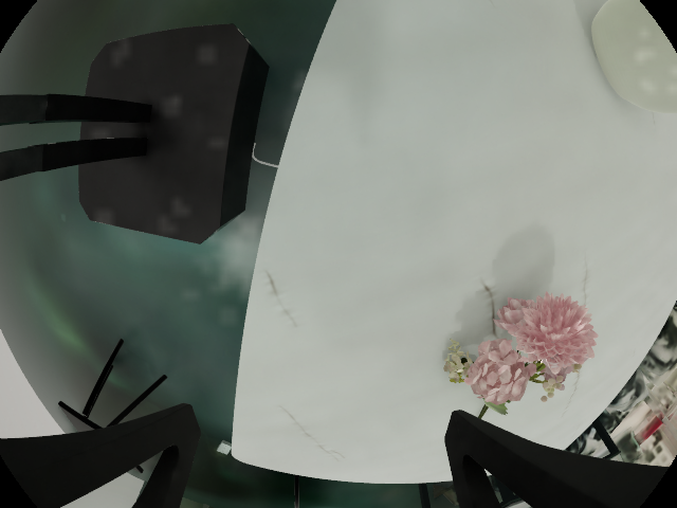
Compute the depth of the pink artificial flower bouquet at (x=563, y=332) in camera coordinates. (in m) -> Roughly 0.130 metres.
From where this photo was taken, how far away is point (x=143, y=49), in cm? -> Roughly 47.1 centimetres.
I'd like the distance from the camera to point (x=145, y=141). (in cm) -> Roughly 56.6 centimetres.
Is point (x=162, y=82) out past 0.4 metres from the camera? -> Yes.
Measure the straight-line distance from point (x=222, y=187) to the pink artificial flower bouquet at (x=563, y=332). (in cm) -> Roughly 70.2 centimetres.
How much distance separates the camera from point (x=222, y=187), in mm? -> Roughly 631 millimetres.
